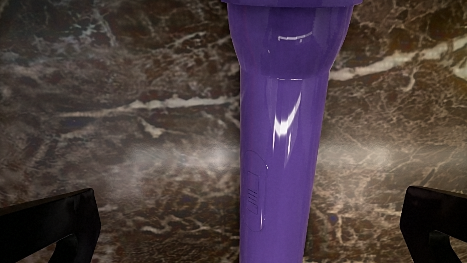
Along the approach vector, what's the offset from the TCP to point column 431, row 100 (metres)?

0.070

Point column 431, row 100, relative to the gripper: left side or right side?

right

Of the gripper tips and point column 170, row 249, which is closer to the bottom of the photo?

point column 170, row 249

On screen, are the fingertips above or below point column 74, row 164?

below

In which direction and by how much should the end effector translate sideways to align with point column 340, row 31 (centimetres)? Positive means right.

+3.1

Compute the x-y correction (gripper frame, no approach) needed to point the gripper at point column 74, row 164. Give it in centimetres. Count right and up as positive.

-9.0, -2.1

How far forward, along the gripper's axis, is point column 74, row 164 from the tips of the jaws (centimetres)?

7.6

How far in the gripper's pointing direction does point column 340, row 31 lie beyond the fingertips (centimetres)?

3.0

